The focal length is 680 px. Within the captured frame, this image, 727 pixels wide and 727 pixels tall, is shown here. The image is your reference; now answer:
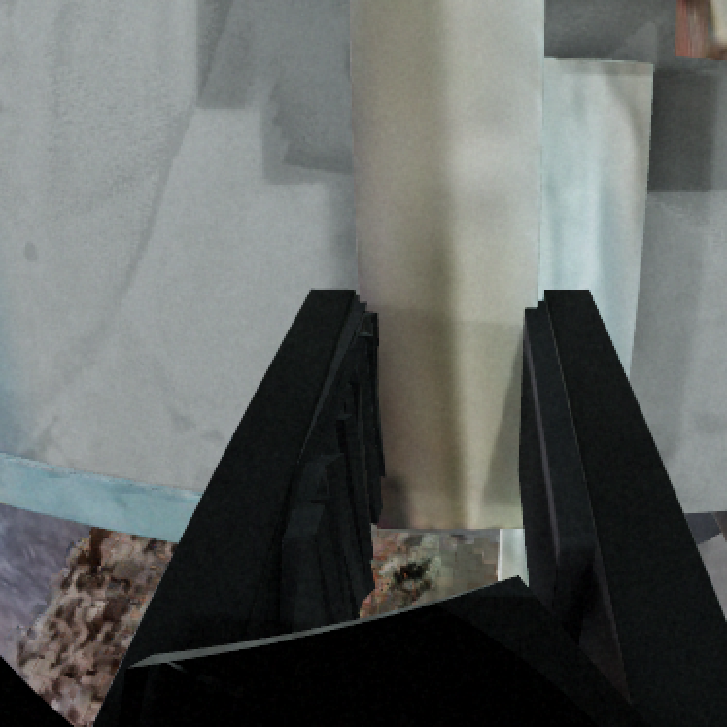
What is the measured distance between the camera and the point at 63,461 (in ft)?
0.929

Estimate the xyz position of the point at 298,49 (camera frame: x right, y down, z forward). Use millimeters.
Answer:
(-22, -94, 192)

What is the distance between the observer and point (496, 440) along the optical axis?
0.099m

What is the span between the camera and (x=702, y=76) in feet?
0.580

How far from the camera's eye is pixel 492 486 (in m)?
0.103

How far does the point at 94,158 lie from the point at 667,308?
20.4 cm

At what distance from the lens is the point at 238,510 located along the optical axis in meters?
0.059

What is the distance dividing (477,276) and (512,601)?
74 millimetres

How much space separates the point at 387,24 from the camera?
75 mm

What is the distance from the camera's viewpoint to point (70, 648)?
0.953 meters

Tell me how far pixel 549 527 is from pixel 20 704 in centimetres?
5.4

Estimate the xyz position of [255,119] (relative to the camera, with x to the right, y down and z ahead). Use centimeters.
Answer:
(-3.6, -7.5, 20.4)

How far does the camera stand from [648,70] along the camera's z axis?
16.1 cm

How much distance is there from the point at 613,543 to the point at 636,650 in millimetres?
11

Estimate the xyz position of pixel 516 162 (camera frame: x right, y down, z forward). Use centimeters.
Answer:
(1.9, -2.5, 8.0)

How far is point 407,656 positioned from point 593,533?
0.040 meters

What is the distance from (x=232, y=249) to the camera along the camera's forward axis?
22.5 centimetres
